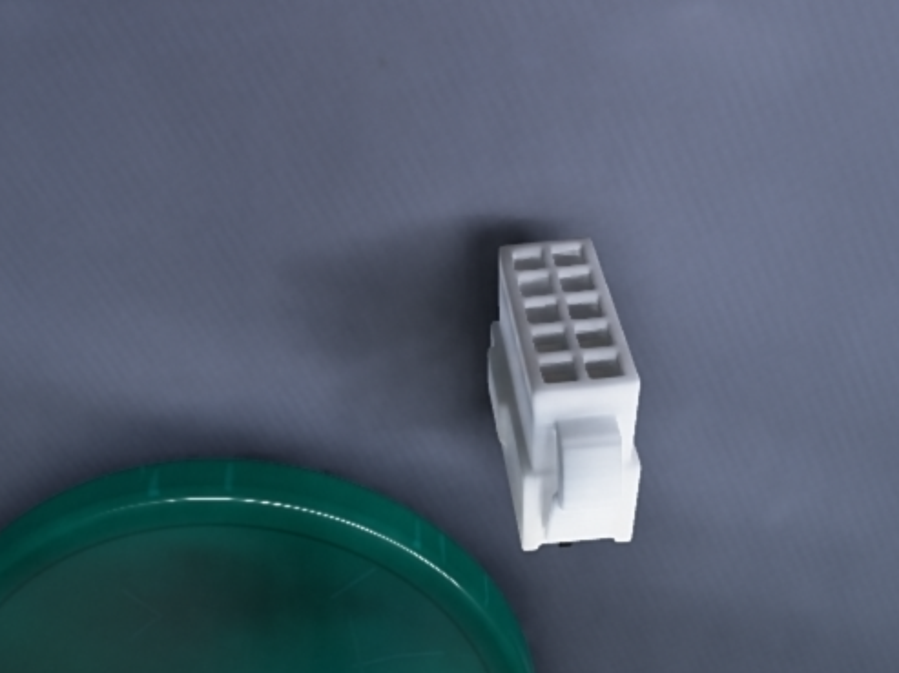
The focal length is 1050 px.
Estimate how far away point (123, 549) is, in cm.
13.3
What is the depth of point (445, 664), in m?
0.14
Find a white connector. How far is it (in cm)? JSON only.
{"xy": [555, 400], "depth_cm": 9.8}
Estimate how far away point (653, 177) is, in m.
0.12
